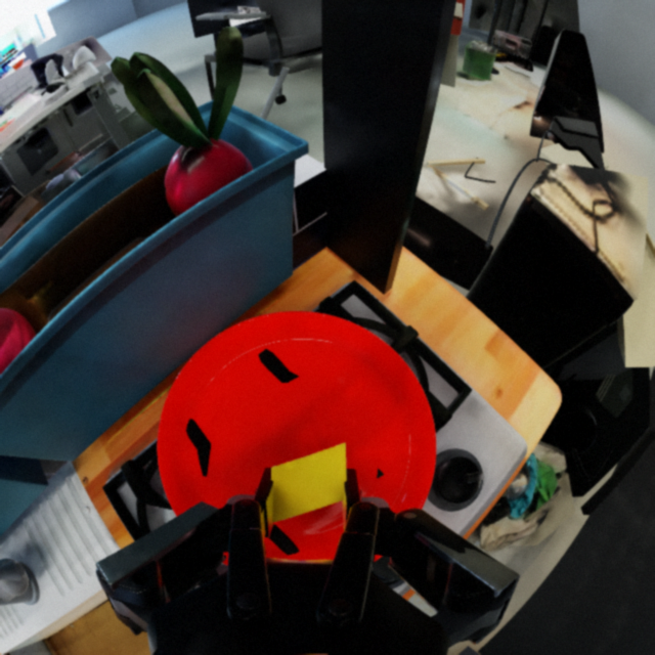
Relative to the camera, is the yellow block at x=316, y=470 nearer than point x=529, y=384? Yes.
Find the depth of point x=76, y=520. Point x=76, y=520 sits about 0.205 m away.
Which one is more in the foreground, the stove knob at x=454, y=485 or the radish plant at x=164, y=96? The radish plant is closer.
Assess if point x=579, y=431 is at a larger distance from the camera than point x=418, y=31. Yes.
Is point x=310, y=392 or is point x=557, y=301 the farther one from the camera? Point x=557, y=301, by depth.
Can you measure the stove knob at x=454, y=485 to the radish plant at x=164, y=96? Just about 0.272 m.
Along the viewing direction, how far away is point x=464, y=170? The camera is 1.230 m from point x=464, y=170.
